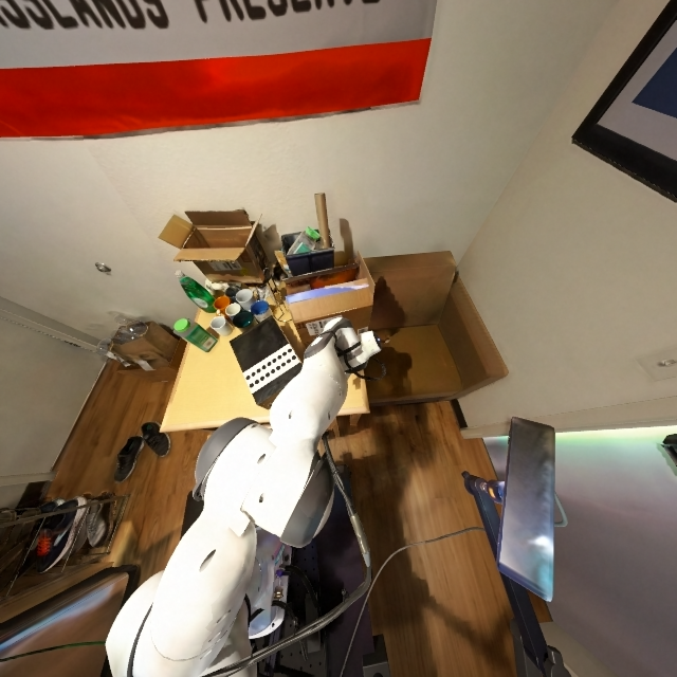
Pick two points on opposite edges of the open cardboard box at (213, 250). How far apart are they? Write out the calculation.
Real size ≈ 34.7 cm
Edges: (212, 210), (214, 282)
Size in pixels = √((214 - 212)² + (282 - 210)²) = 72 px
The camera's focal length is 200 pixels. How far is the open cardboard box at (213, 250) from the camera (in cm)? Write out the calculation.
Depth = focal length × real size / size in pixels = 200 × 34.7 / 72 = 96.4 cm
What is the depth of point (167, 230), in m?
0.90
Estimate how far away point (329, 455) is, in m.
0.30
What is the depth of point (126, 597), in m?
1.12
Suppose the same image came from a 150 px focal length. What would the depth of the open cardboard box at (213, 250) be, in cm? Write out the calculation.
Depth = focal length × real size / size in pixels = 150 × 34.7 / 72 = 72.3 cm
